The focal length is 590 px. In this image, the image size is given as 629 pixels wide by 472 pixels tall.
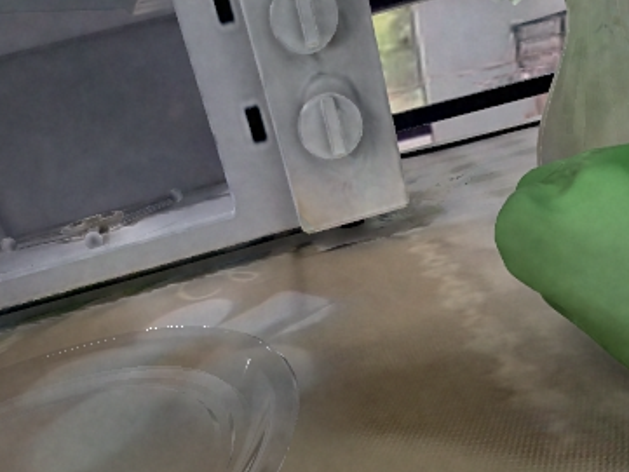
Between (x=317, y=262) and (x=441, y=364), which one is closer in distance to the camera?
(x=441, y=364)

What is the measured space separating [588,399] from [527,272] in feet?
0.173

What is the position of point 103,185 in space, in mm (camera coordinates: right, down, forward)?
(-244, -56, 703)

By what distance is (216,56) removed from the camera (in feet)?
1.414

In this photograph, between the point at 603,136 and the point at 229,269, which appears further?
the point at 229,269

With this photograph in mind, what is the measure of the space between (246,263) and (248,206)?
0.051m

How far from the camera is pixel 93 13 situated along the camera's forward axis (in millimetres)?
569

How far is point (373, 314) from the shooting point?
309mm

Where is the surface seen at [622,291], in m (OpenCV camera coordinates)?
(0.081, 0.015, 0.151)

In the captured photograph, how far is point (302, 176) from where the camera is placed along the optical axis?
0.420m

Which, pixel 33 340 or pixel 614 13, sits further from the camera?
pixel 33 340

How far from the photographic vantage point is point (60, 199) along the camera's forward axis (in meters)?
0.701

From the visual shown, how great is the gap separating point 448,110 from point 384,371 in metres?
0.820

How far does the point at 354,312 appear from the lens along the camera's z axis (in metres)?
0.318

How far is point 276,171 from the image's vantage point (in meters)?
0.452

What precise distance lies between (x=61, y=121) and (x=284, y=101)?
382 millimetres

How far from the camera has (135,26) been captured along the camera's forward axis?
67.4 cm
